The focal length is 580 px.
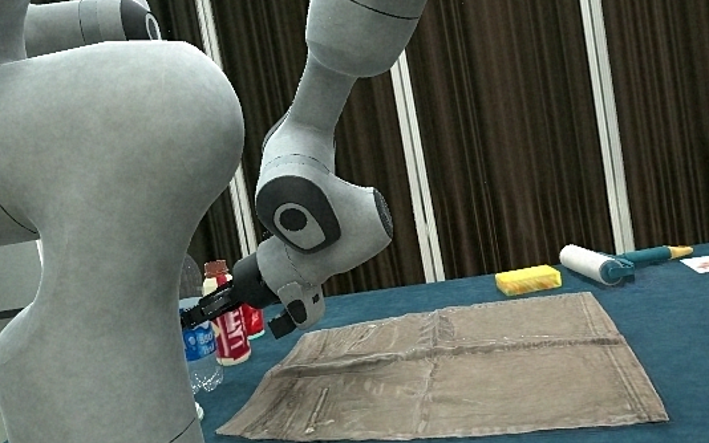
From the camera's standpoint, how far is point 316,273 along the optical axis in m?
0.75

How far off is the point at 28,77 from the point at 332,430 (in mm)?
479

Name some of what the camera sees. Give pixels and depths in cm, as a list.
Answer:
- lint roller (596, 261): 98.2 cm
- beige cloth (570, 349): 73.7 cm
- yellow sponge (547, 273): 101.8 cm

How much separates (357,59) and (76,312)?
35.1 cm

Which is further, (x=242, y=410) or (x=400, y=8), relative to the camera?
(x=242, y=410)

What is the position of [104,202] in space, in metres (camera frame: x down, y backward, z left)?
(-0.011, -0.320, 0.135)

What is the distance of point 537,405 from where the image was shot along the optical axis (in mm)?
618

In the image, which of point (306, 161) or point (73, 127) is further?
point (306, 161)

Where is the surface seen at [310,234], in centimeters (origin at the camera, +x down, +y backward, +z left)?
(1.5, -69.0, 5.2)

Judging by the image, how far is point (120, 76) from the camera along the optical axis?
31.4 cm

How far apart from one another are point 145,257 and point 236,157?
0.261ft

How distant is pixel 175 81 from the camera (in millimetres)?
317

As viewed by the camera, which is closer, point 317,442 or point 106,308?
point 106,308

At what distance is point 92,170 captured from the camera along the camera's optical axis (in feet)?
1.03

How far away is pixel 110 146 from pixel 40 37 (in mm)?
444

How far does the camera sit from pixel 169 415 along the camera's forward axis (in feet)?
1.22

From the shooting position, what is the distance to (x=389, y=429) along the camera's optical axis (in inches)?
24.70

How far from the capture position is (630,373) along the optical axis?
0.65 metres
